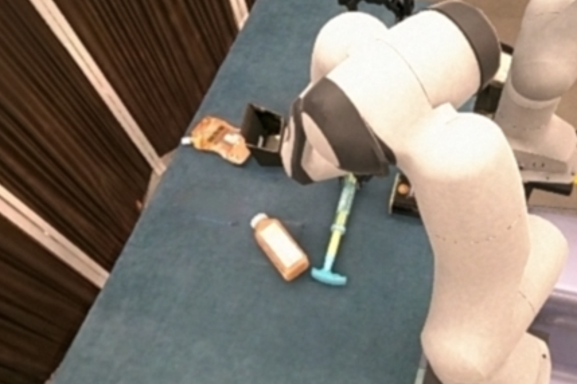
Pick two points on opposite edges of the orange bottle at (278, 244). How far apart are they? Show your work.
Physical span ~ 14.6 cm
Endpoints: (259, 220), (299, 272)
Span in pixels = sqrt((299 - 259)**2 + (272 - 220)**2) = 66 px
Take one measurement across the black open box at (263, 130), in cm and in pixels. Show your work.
Physical span ~ 13.5 cm
Endpoints: (259, 165), (266, 110)
Span in pixels = sqrt((266 - 259)**2 + (165 - 110)**2) = 55 px
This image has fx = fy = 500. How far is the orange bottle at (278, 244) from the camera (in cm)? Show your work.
Distance from the camera = focal length * physical span / span in pixels = 500 * 14.6 / 66 = 110.6 cm
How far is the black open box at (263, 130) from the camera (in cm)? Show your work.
Distance from the camera = focal length * physical span / span in pixels = 500 * 13.5 / 55 = 122.7 cm
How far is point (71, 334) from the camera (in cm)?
172.3
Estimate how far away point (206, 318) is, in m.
1.077
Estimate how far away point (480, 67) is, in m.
0.494
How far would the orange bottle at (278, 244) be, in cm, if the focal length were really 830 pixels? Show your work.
Distance from the camera = focal length * physical span / span in pixels = 830 * 14.6 / 66 = 183.6 cm
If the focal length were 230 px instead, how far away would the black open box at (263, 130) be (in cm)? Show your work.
Distance from the camera = focal length * physical span / span in pixels = 230 * 13.5 / 55 = 56.5 cm
